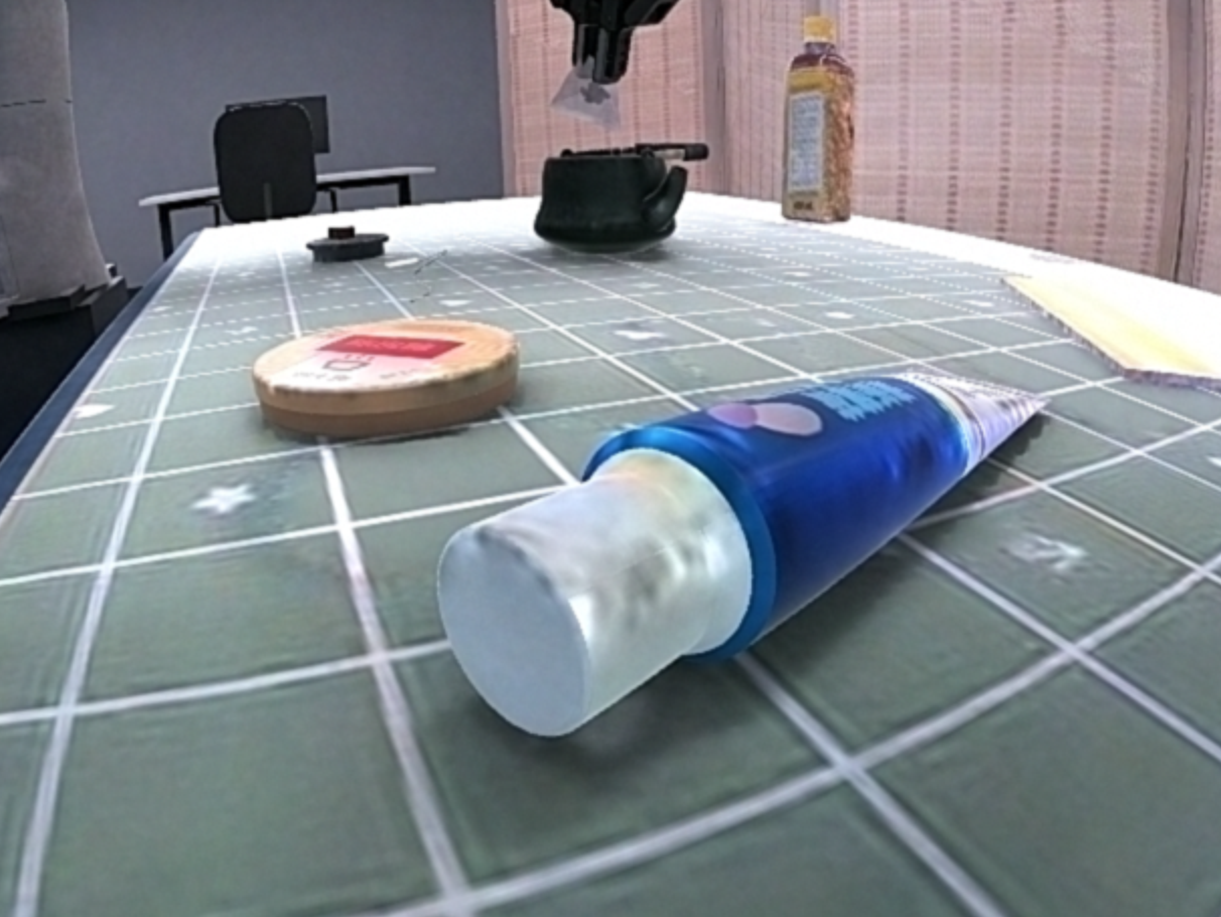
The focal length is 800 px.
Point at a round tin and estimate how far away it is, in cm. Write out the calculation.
Location: (430, 375)
Endpoints: (256, 393), (519, 363)
Span in the image = sqrt((519 - 256)^2 + (393 - 363)^2) = 265 px
True span: about 7.4 cm
Depth = focal length * true span / span in the image = 800 * 7.4 / 265 = 22.3 cm
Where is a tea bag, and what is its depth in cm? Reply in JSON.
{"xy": [593, 95], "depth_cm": 48.8}
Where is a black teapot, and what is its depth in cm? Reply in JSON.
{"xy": [593, 186], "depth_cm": 47.8}
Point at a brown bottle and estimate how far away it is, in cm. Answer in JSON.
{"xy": [823, 172], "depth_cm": 68.4}
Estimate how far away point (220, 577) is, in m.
0.140
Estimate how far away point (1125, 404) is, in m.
0.213
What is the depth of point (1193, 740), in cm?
8.1
